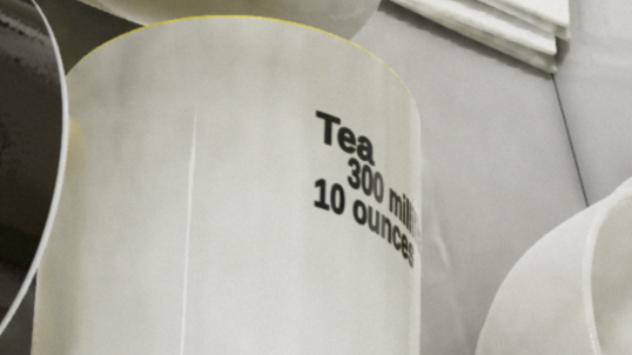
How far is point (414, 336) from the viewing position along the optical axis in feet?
1.54

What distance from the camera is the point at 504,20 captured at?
675 millimetres

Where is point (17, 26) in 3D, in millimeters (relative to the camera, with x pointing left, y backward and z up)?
(52, -402, 26)

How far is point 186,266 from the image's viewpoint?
0.44 metres

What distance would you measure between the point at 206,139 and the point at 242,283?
3.4 centimetres

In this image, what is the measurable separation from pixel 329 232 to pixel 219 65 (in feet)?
0.14

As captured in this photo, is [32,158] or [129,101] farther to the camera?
[129,101]

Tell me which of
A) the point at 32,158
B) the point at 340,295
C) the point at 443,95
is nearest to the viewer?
the point at 32,158

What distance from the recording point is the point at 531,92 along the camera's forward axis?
2.265ft

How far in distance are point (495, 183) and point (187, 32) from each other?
0.655 ft

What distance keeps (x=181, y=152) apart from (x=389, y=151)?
1.84 inches

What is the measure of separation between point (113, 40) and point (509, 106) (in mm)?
219

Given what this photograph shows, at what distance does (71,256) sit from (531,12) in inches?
9.90

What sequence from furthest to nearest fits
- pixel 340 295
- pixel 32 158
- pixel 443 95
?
pixel 443 95, pixel 340 295, pixel 32 158

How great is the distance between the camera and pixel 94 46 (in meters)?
0.55

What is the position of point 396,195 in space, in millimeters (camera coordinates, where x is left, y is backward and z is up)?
(-17, -475, -4)

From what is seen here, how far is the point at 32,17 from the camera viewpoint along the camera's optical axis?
40.9 centimetres

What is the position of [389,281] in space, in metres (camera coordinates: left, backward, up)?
(-0.015, -0.462, -0.021)

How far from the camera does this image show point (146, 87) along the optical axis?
0.47m

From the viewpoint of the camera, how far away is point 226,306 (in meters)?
0.44

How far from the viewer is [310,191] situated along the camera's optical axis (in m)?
0.46

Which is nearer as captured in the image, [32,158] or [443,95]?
[32,158]
